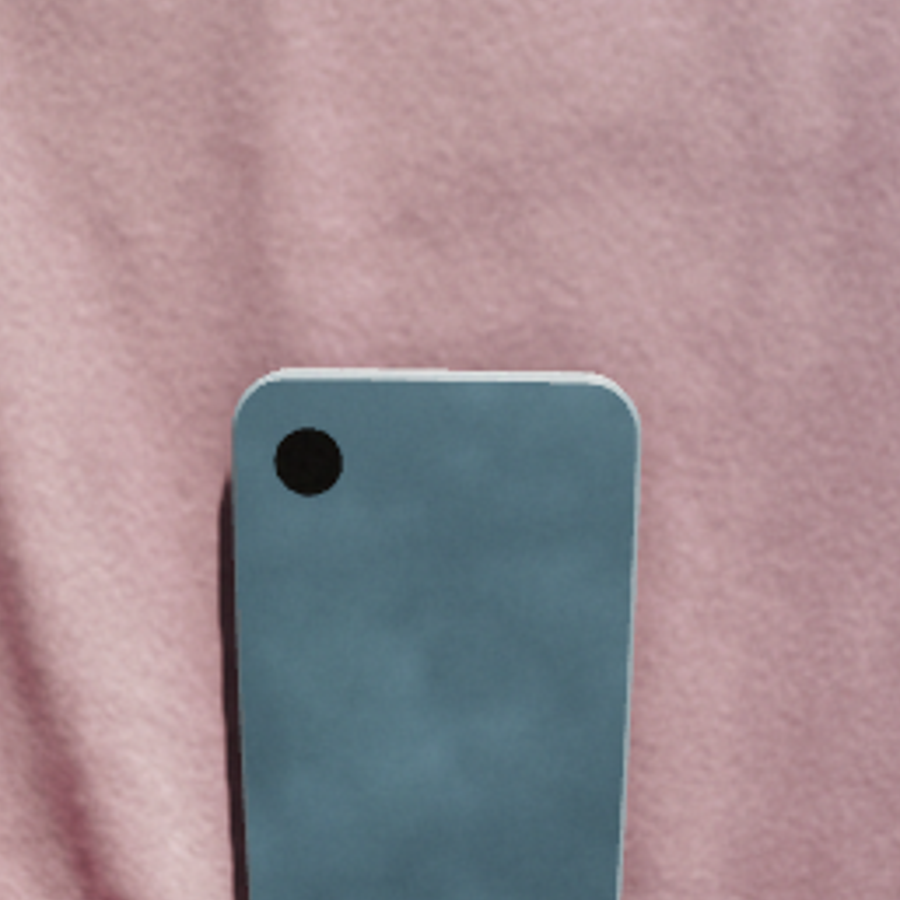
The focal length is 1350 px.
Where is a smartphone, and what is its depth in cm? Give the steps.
Location: (506, 733)
Endpoints: (242, 731), (629, 731)
Span in pixels = 629 - 242 = 387 px
Physical span ≈ 7.1 cm
Distance from the camera = focal length * physical span / span in pixels = 1350 * 7.1 / 387 = 24.8 cm
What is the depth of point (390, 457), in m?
0.232
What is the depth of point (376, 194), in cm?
23.3
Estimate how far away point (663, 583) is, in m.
0.245
